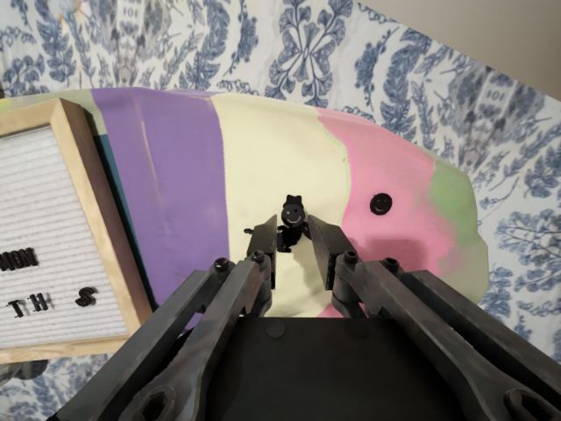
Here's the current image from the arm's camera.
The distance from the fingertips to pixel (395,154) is 96 millimeters.
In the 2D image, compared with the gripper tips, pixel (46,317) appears lower.
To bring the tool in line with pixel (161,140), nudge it left.
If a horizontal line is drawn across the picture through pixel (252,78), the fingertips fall below it.
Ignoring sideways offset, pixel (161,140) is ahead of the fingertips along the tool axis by 35 millimeters.
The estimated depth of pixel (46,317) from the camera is 181 millimeters.
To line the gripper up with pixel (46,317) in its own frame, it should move 248 millimeters left and 114 millimeters down.
